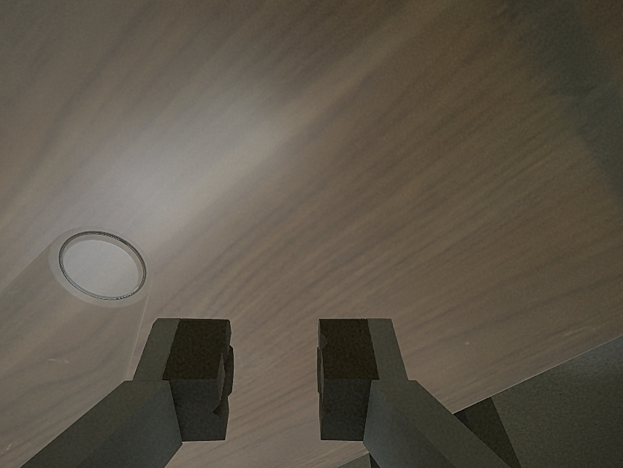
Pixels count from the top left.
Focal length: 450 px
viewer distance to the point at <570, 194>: 0.215 m
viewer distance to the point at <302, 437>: 0.312 m
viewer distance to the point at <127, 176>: 0.201 m
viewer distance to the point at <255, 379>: 0.278 m
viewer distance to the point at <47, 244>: 0.220 m
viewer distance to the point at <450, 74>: 0.183 m
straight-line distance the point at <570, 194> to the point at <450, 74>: 0.085 m
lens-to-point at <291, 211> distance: 0.214 m
